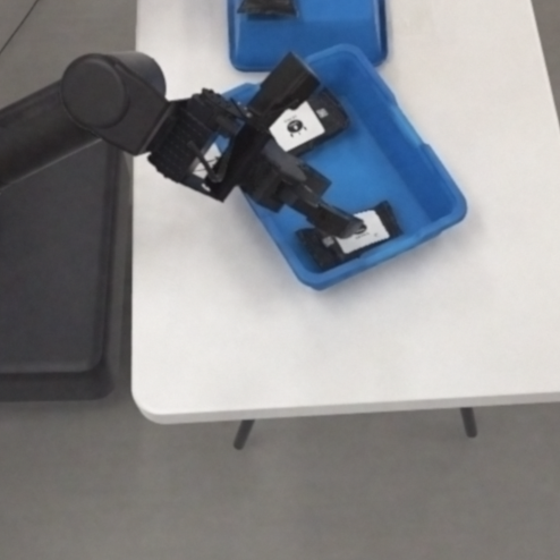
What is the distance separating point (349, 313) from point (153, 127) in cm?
38.3

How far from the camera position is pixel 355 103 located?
1262mm

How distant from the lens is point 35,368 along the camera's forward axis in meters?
1.674

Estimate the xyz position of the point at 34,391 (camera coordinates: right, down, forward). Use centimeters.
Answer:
(-48.1, 21.9, 173.7)

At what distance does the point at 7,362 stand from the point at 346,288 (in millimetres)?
816

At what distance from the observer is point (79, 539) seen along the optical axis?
175.9 cm

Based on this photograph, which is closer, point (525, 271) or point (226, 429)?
point (525, 271)

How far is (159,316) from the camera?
3.726 feet

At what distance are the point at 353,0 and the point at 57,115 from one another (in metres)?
0.534

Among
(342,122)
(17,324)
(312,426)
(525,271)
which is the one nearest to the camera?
(525,271)

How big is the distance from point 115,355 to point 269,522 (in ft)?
1.493

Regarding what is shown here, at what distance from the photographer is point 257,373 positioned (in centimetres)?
109.3

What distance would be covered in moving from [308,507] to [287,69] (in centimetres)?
107.5

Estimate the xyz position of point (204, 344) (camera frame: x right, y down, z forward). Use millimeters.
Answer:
(-95, 81, 1115)

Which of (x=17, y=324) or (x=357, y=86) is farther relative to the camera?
(x=17, y=324)

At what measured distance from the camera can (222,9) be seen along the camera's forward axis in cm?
137.2

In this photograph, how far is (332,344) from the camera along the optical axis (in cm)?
110.6

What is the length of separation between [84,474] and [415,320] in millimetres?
973

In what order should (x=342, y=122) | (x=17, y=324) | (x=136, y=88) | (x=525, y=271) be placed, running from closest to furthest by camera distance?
1. (x=136, y=88)
2. (x=525, y=271)
3. (x=342, y=122)
4. (x=17, y=324)

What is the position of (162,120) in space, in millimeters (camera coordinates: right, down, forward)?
(-116, -158, 882)

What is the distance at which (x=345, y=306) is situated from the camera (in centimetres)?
112.9

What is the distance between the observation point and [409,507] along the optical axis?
175.2cm

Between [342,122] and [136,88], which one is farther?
[342,122]
